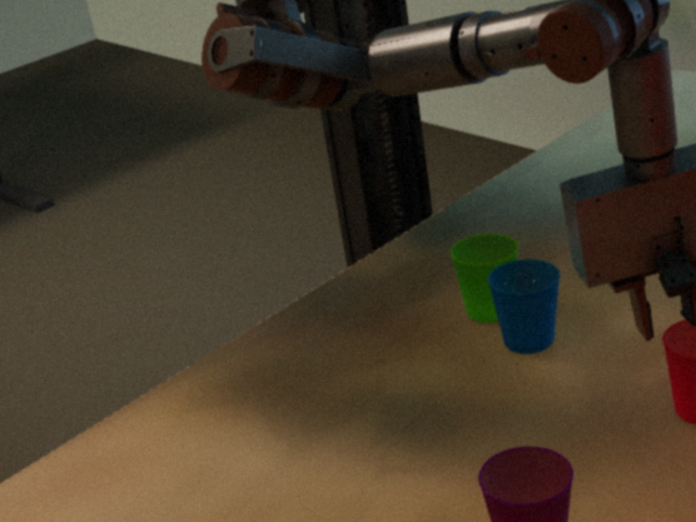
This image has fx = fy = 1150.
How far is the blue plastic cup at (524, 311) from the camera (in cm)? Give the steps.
Physical size ~ 10.2 cm
Edges: (524, 259), (524, 353)
Size in pixels = 353 - 259 = 94 px
Distance = focal length * physical size / size in pixels = 1150 * 10.2 / 94 = 124.8 cm
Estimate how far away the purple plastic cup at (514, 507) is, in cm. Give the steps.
Physical size ~ 6.5 cm
Edges: (485, 504), (568, 513)
Size in pixels = sqrt((568 - 485)**2 + (513 - 504)**2) = 83 px
Distance = focal length * physical size / size in pixels = 1150 * 6.5 / 83 = 90.1 cm
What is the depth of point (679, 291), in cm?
95.5
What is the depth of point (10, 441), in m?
2.57
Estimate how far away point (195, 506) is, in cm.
107.0
